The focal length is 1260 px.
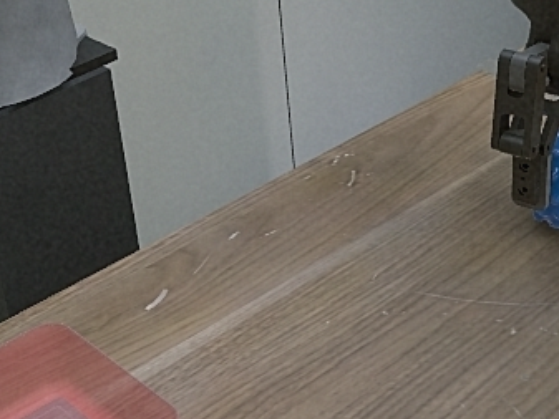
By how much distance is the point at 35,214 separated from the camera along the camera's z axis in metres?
1.057

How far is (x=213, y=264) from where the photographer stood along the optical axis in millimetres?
795

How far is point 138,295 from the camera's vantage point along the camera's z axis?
773mm

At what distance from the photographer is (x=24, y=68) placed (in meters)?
1.002

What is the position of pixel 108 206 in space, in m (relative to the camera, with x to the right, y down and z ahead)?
(-0.150, -0.003, 1.109)

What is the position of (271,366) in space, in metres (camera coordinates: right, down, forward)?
(-0.005, 0.087, 0.706)

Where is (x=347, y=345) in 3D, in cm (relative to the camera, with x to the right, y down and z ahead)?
(3.8, 7.6, 71.7)

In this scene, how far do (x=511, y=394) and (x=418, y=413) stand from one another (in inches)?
1.98

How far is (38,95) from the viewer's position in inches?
40.35

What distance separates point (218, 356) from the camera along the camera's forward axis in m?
0.717

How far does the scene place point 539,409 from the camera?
25.98 inches

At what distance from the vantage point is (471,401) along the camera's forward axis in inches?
26.34

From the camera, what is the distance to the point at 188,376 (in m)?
0.704

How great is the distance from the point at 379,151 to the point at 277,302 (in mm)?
186
